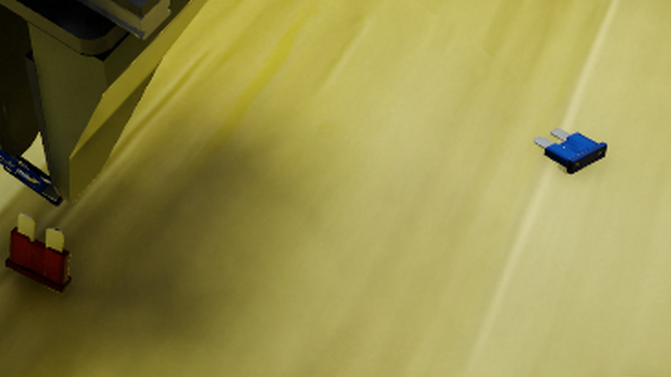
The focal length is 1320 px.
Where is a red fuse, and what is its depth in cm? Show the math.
Pixel: (48, 266)
Edges: (9, 236), (69, 266)
Size in the image = √((69 - 9)² + (266 - 236)²) = 67 px
Actual size ≈ 1.9 cm
Depth = focal length × actual size / size in the image = 1320 × 1.9 / 67 = 37.4 cm
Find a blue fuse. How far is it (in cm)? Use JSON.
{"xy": [35, 174], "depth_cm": 33.8}
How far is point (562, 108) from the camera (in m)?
0.475
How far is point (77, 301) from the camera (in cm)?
36.4
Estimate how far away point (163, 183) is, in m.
0.410
